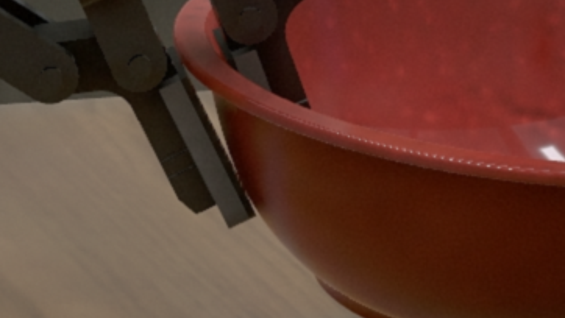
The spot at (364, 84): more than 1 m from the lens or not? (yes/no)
No.
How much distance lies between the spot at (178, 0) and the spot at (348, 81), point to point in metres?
1.543 m.
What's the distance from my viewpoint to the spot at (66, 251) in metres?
0.862 m.
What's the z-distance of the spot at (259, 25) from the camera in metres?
0.677 m.
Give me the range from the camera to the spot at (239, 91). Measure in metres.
0.664 m.
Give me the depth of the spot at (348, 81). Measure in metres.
0.765 m.
